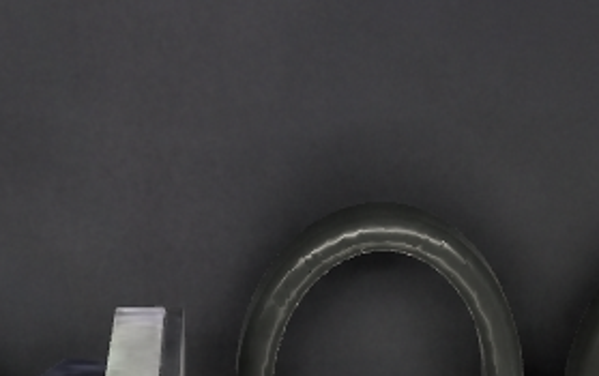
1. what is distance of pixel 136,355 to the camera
14.0 centimeters
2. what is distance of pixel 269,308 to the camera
16.0 centimeters
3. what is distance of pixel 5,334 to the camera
16.9 centimeters
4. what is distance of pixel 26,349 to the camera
16.9 centimeters
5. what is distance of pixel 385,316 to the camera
17.0 centimeters
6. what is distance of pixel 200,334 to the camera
17.0 centimeters
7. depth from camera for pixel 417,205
16.6 centimeters
